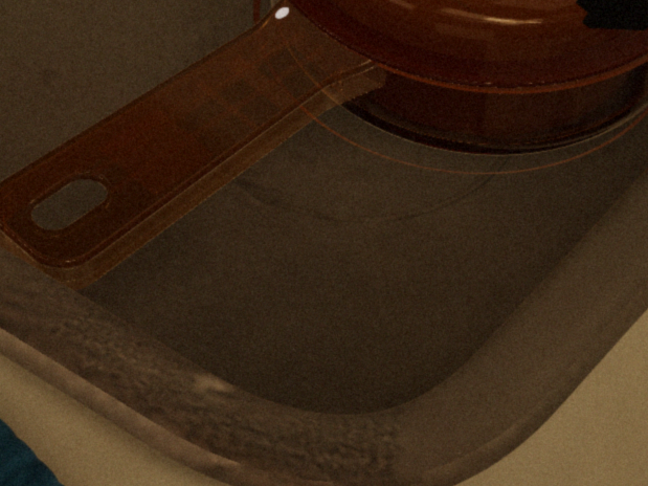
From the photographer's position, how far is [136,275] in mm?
567

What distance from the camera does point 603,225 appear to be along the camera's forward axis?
1.605 feet

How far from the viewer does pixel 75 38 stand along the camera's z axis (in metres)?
0.603

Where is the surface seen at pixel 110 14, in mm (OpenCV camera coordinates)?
(-39, -42, 608)

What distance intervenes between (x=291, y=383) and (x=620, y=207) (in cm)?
8.4

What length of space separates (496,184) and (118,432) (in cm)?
13.9

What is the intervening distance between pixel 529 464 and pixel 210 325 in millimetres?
108

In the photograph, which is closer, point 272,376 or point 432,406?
point 432,406

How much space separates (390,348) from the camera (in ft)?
1.833

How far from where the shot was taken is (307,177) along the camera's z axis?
0.583 metres

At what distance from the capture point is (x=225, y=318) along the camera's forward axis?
1.841 feet

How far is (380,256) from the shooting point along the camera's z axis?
22.53 inches

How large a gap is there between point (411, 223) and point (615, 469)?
121mm

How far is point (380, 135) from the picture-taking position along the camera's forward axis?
591 mm

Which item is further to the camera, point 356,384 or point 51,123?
point 51,123

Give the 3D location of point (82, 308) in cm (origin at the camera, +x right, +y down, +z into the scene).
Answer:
(-3.5, 0.9, 47.3)

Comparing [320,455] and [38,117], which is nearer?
[320,455]
